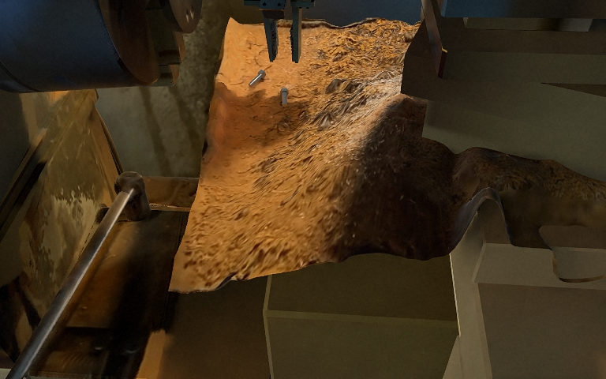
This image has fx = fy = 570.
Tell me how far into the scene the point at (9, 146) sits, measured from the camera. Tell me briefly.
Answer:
I'd estimate 0.708 m.
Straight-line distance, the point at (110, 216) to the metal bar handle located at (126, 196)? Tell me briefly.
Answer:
That's roughly 0.048 m.
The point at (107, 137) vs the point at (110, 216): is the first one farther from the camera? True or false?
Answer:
True.
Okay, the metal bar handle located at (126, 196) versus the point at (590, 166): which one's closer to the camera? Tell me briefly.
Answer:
The point at (590, 166), it seems.
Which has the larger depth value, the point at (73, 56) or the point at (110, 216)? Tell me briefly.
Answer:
The point at (110, 216), I'd say.
